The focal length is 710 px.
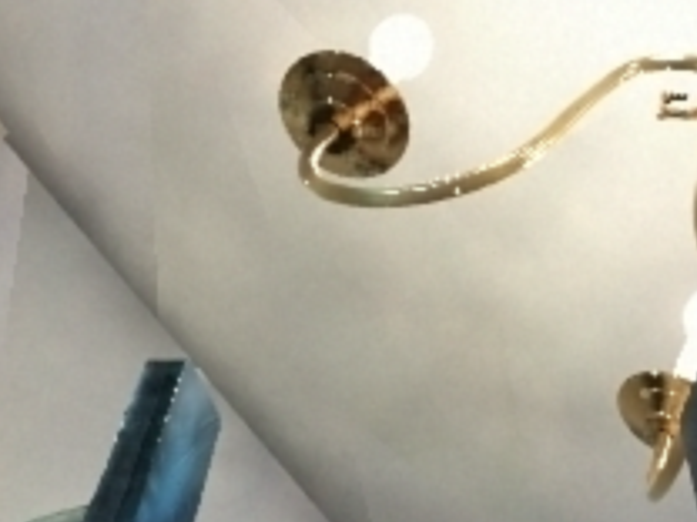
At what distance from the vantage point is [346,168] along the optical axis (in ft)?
1.47

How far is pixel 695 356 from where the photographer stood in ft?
1.65

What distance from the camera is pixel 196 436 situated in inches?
5.06

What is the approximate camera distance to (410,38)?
1.614 feet

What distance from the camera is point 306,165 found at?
14.63 inches

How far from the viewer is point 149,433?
4.58 inches

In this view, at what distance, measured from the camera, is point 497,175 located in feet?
1.03
